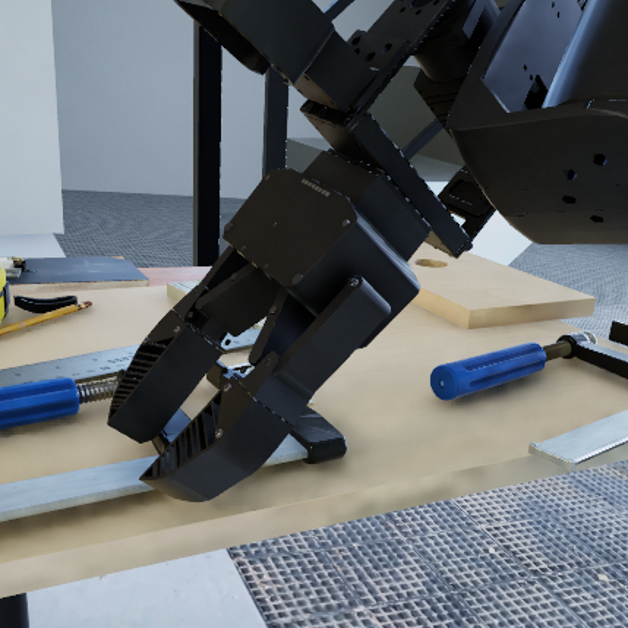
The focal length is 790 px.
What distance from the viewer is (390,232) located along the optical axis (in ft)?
1.169

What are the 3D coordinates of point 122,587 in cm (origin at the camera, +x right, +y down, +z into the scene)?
(-37.9, 54.1, 154.3)

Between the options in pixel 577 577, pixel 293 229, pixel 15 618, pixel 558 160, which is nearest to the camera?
pixel 558 160

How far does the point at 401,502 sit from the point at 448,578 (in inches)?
54.70

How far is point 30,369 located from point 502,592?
1.404m

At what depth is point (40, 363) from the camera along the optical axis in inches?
20.63

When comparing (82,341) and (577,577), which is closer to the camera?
(82,341)

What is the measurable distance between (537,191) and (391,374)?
0.256 meters

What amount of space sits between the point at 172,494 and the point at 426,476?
5.33 inches

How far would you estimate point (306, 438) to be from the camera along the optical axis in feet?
1.354

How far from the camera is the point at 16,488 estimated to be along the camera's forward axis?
346mm

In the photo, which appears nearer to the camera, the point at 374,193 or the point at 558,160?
the point at 558,160

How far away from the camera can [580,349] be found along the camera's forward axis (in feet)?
1.896

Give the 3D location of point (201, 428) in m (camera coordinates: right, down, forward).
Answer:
(-0.048, 0.049, 0.337)

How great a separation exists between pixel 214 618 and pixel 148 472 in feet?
4.091

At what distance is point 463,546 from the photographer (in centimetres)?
181.9

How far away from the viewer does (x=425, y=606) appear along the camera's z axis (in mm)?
1583

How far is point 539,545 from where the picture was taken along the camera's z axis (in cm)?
186.0

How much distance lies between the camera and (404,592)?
1.623 meters

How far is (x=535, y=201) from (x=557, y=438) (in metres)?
0.158

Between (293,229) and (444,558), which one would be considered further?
(444,558)

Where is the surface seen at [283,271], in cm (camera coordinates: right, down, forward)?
(-1.3, -1.8, 33.7)

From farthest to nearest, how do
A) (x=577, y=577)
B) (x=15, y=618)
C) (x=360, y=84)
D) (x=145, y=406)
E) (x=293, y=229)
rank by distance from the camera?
(x=577, y=577), (x=15, y=618), (x=145, y=406), (x=293, y=229), (x=360, y=84)
